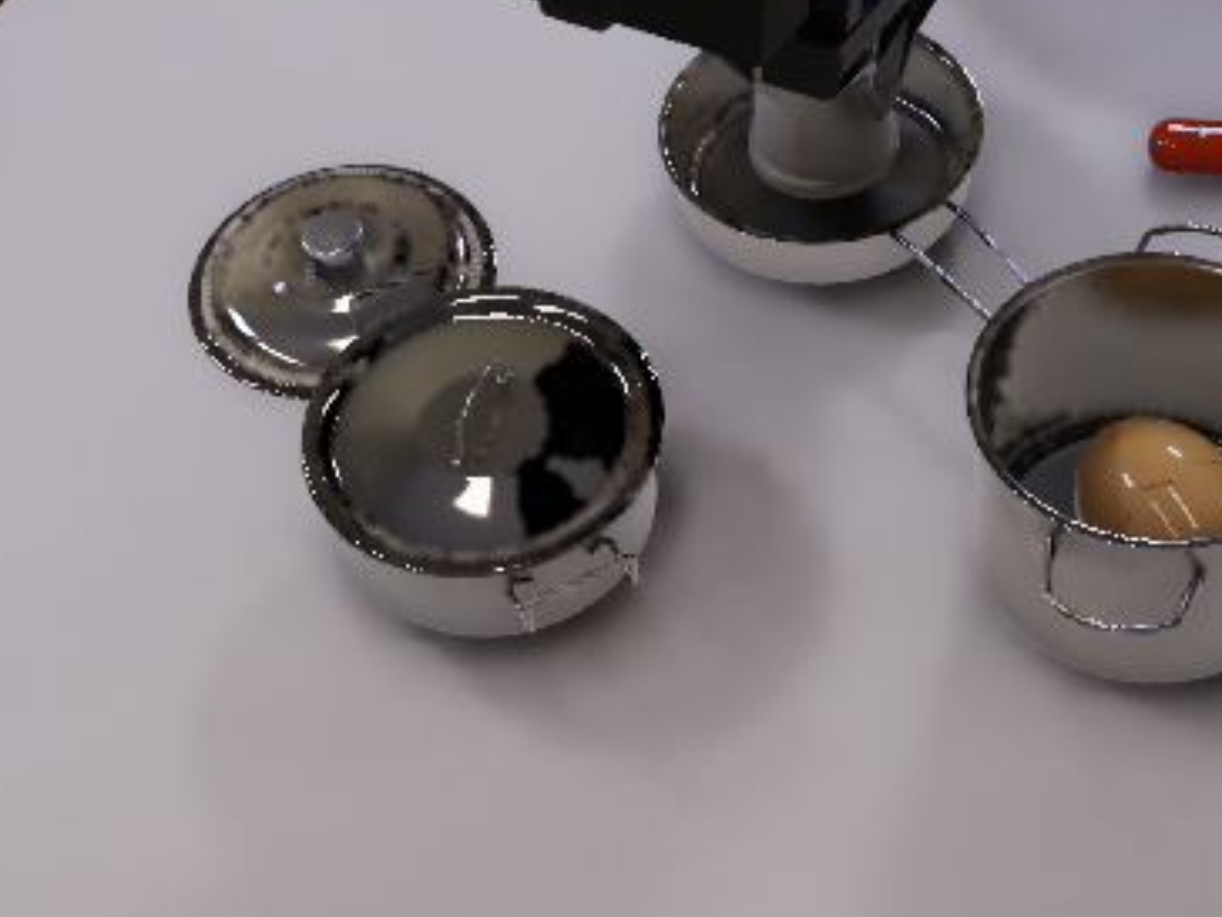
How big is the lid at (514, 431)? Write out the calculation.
Actual size: about 9.7 cm
Opposite edges: (302, 431), (658, 431)
Apparent size = 658 - 302 = 356 px
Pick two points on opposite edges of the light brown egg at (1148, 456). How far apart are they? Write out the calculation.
Actual size: about 3.6 cm
Opposite edges: (1074, 498), (1195, 431)
Apparent size = sqrt((1195 - 1074)^2 + (498 - 431)^2) = 138 px
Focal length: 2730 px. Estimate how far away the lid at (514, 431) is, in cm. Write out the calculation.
Distance = focal length * actual size / apparent size = 2730 * 9.7 / 356 = 74.4 cm
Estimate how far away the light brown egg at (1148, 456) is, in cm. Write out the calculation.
Distance = focal length * actual size / apparent size = 2730 * 3.6 / 138 = 71.2 cm
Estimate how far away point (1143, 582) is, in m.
0.68
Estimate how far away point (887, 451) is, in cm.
77.1
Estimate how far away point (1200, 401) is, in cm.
75.6
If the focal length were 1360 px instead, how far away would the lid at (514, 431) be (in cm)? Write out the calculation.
Distance = focal length * actual size / apparent size = 1360 * 9.7 / 356 = 37.1 cm
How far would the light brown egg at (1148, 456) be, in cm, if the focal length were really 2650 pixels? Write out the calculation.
Distance = focal length * actual size / apparent size = 2650 * 3.6 / 138 = 69.1 cm
